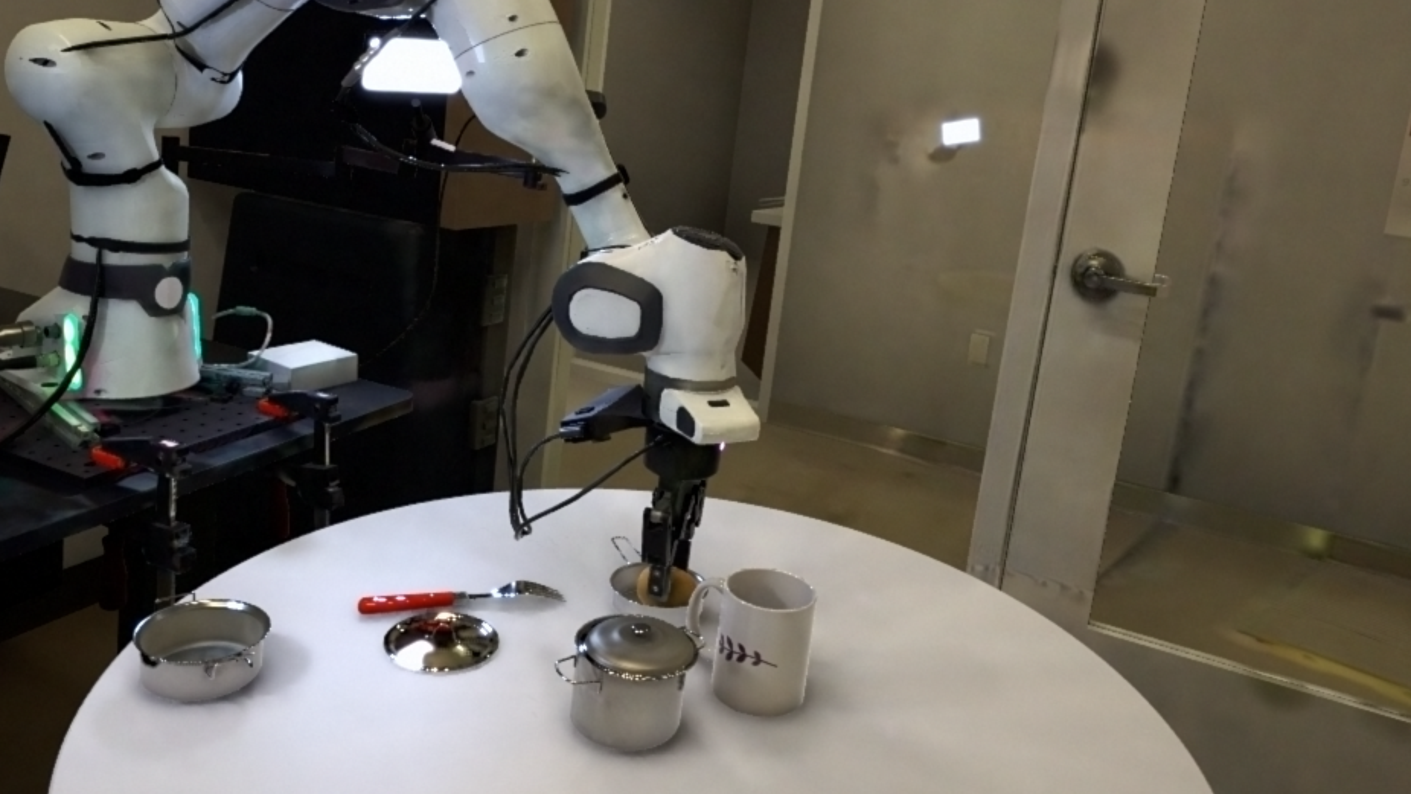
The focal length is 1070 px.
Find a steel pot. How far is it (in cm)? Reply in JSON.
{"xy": [192, 633], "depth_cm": 90.1}
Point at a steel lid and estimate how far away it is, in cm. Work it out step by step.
Pixel: (430, 642)
Edges: (382, 642), (499, 642)
Apparent size = 499 − 382 = 117 px
True size ≈ 10.1 cm
Distance from the camera = focal length × true size / apparent size = 1070 × 10.1 / 117 = 92.4 cm
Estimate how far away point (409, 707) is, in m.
0.855
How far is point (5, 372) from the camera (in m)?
1.146
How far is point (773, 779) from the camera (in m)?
0.821
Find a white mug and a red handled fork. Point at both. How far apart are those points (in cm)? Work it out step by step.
White mug: at (777, 601), depth ≈ 96.6 cm
Red handled fork: at (364, 605), depth ≈ 98.1 cm
Gap across the image ≈ 37.9 cm
Depth gap = 98.1 − 96.6 = 1.5 cm
Total distance = √(gap across the image² + depth gap²) = √(37.9² + 1.5²) = 37.9 cm
